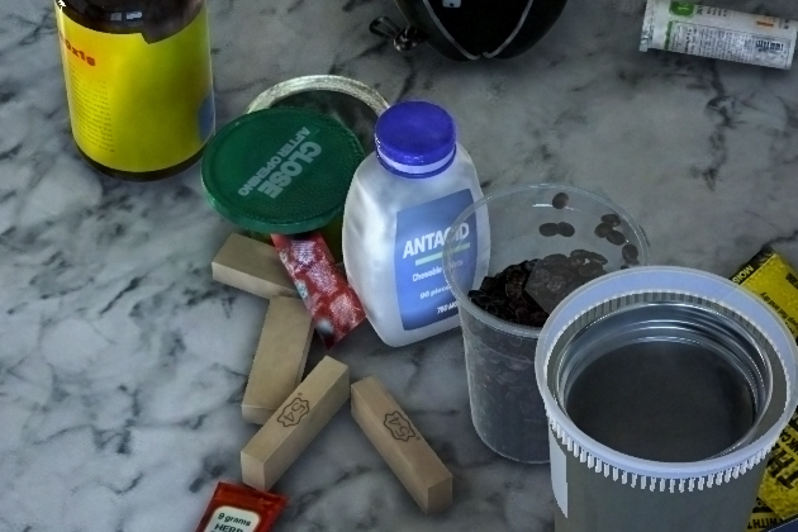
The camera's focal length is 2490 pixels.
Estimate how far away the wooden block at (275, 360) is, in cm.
129.5
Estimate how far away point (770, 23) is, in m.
1.416
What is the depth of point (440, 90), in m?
1.428
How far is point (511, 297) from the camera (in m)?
1.210
